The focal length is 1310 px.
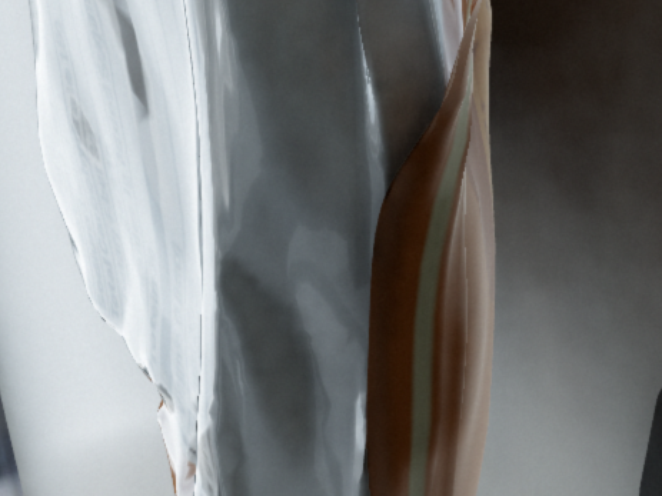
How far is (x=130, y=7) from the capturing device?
107 millimetres

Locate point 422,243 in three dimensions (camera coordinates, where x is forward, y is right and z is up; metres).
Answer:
(0.078, 0.005, 0.000)

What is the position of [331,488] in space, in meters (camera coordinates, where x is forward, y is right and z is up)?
(0.097, 0.000, -0.018)

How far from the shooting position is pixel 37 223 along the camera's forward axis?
1.179 feet

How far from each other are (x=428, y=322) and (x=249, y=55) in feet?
0.068

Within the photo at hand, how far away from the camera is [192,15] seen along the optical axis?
89mm

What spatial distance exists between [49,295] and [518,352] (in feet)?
0.814

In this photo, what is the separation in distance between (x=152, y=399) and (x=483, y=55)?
19.4cm

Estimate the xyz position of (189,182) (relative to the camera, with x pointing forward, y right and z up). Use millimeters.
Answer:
(108, -12, 5)

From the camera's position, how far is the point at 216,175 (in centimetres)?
9.3

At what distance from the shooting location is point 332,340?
0.092 m

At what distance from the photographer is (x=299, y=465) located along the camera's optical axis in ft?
0.325

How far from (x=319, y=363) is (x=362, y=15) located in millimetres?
27

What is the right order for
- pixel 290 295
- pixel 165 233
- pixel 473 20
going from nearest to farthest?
pixel 473 20, pixel 290 295, pixel 165 233

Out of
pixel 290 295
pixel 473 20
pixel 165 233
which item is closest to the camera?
pixel 473 20

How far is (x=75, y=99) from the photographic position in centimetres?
12.8

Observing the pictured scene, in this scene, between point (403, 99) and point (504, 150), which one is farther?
point (504, 150)

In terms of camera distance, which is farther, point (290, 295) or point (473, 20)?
point (290, 295)

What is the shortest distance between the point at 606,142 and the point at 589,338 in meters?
0.021

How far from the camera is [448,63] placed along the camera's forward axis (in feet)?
0.256

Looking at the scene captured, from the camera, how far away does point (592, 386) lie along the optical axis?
5.11 inches

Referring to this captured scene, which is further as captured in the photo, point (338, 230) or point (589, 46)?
point (589, 46)

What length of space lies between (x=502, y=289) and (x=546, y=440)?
1.7 centimetres
